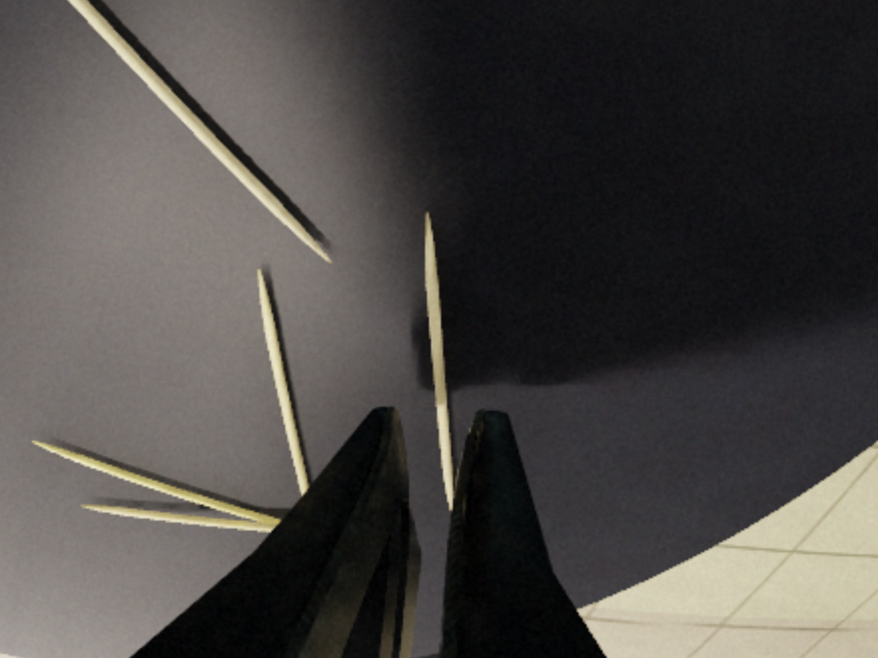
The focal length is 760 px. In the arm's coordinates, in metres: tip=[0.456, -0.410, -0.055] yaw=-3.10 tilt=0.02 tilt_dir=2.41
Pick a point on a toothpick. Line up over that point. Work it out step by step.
Toothpick: at (430, 266)
Where the gripper would land: (440, 390)
Gap right in the image ≈ 0.001 m
Gap up in the image ≈ 0.022 m
Image right, in the arm's axes = (cos(yaw), sin(yaw)) = (cos(-3.10), sin(-3.10)) = (-0.999, -0.042)
Image up, in the arm's axes = (-sin(yaw), cos(yaw)) = (0.042, -0.999)
Move = gap right × image right + gap up × image up = 0.001 × (-0.999, -0.042) + 0.022 × (0.042, -0.999) = (0.000, -0.022) m
Goal = tip + move = (0.456, -0.410) + (0.000, -0.022) = (0.456, -0.432) m
Length of the move = √(0.000² + (-0.022)²) = 0.022 m
Lined up before moving (within 0.02 m)? 0.022 ≥ 0.02, so no
